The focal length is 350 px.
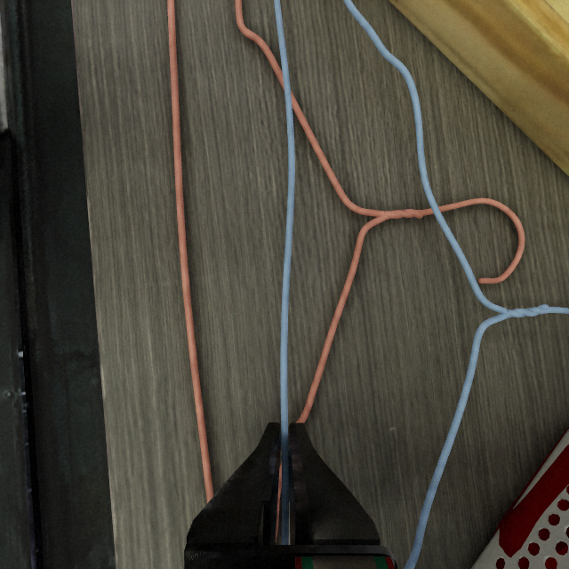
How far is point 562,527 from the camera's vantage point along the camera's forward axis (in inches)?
7.33

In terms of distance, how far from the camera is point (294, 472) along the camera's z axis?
140 millimetres

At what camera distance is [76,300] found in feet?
0.71

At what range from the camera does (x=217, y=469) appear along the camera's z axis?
21.2cm

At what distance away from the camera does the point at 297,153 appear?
0.23 meters

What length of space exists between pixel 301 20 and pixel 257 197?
12.2cm

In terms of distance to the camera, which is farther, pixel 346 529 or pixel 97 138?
pixel 97 138

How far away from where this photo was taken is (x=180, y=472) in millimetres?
210

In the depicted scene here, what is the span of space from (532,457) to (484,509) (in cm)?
4.8

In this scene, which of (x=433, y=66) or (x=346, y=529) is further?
(x=433, y=66)

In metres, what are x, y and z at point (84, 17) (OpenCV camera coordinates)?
(-0.124, -0.166, 0.216)

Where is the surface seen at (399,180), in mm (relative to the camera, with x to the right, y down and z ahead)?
(77, -69, 232)

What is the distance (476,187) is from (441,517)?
21.9 cm

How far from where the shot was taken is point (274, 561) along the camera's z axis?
104 mm

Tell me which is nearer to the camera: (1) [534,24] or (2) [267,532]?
(2) [267,532]

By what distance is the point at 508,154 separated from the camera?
24.0 centimetres

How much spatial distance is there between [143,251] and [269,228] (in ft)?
0.26
